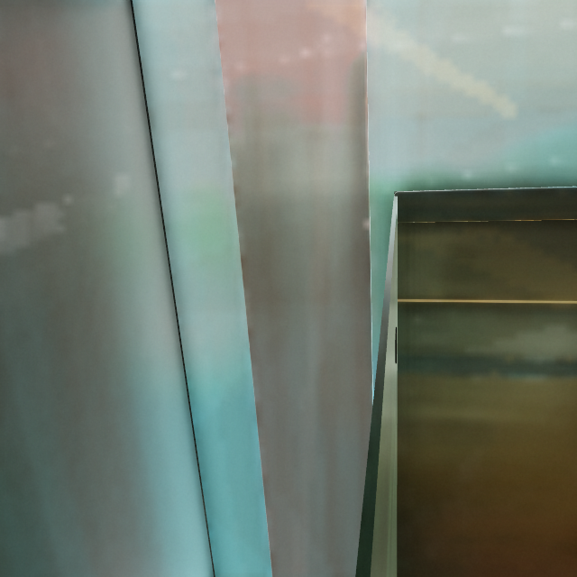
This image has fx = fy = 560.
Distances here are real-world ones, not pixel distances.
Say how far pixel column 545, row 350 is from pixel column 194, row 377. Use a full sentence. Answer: The vector from pixel column 545, row 350 to pixel column 194, row 377 has a length of 129 mm.
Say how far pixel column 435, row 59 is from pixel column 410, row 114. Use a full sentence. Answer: The vector from pixel column 435, row 59 to pixel column 410, row 114 has a length of 17 mm.
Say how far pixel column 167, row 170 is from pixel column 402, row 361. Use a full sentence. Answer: The vector from pixel column 167, row 170 to pixel column 402, row 361 has a length of 103 mm.
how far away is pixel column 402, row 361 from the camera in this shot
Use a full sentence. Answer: The distance between the lens and pixel column 402, row 361 is 181 mm.
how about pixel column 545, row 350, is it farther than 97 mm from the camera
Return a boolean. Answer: True
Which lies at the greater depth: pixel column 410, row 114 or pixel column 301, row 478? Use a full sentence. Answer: Of pixel column 410, row 114 and pixel column 301, row 478, the one farther from the camera is pixel column 301, row 478.
